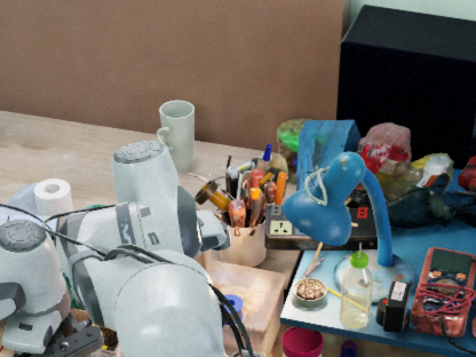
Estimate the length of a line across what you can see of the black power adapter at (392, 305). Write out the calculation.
True size ~ 8.9 cm
Edge pixels: (389, 331), (395, 281)
Apparent size = sqrt((395 - 389)**2 + (331 - 281)**2) = 50 px
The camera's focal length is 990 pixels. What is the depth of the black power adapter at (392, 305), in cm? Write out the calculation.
Distance = focal length * true size / apparent size = 990 * 8.9 / 50 = 176.2 cm
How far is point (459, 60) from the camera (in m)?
2.013
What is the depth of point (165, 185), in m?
1.271
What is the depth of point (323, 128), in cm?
209.3
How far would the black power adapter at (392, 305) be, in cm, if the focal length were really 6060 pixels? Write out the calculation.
Distance = focal length * true size / apparent size = 6060 * 8.9 / 50 = 1078.7 cm
